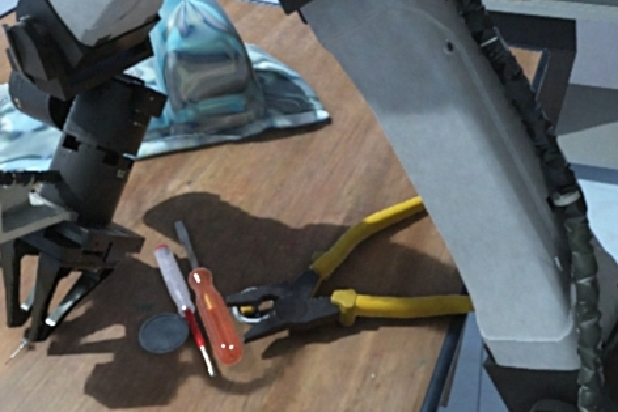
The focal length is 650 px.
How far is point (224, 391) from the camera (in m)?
0.47
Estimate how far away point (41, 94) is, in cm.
50.0
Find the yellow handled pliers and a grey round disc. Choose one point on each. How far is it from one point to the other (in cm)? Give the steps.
Yellow handled pliers: pixel (303, 317), depth ~ 49.3 cm
Grey round disc: pixel (169, 325), depth ~ 51.1 cm
Offset in the image plane ~ 10.6 cm
Depth offset = 51.1 - 49.3 = 1.8 cm
Distance = sqrt(offset in the image plane**2 + depth offset**2) = sqrt(10.6**2 + 1.8**2) = 10.8 cm
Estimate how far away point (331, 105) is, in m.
0.76
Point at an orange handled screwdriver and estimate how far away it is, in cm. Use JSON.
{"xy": [224, 338], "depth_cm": 48.1}
